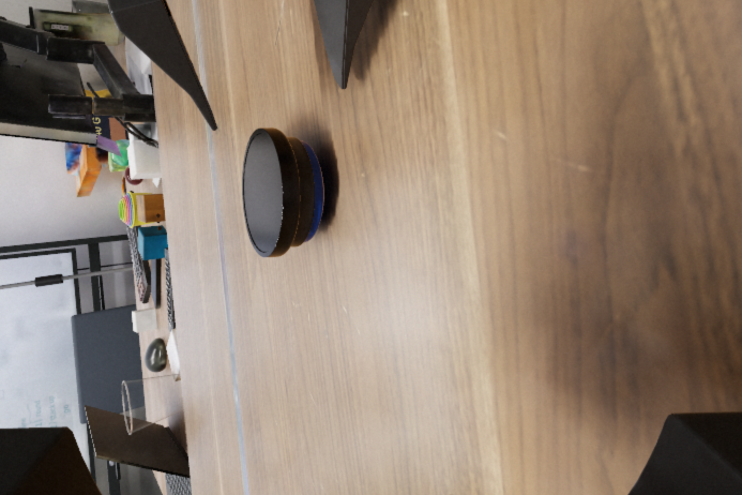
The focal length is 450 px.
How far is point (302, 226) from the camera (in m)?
0.290
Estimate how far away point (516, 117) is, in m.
0.185
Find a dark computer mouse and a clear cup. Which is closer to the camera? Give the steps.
Dark computer mouse: pixel (155, 348), depth ≈ 105.3 cm
Clear cup: pixel (148, 394), depth ≈ 78.2 cm
Compare the depths: 78.2 < 105.3
Closer: clear cup
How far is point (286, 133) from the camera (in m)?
0.358
